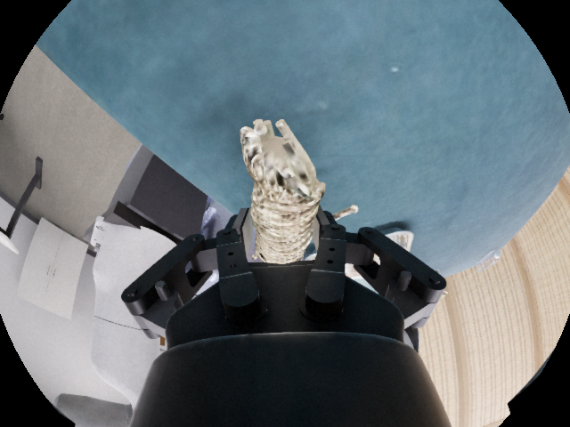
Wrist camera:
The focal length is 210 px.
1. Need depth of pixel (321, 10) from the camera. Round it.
8 cm
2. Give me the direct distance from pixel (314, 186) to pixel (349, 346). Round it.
11 cm
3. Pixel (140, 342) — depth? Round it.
19 cm
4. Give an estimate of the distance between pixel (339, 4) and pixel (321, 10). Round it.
1 cm
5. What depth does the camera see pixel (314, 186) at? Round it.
13 cm
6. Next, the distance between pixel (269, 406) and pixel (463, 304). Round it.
126 cm
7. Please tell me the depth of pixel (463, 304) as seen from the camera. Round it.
73 cm
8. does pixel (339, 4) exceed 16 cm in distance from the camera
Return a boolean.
false
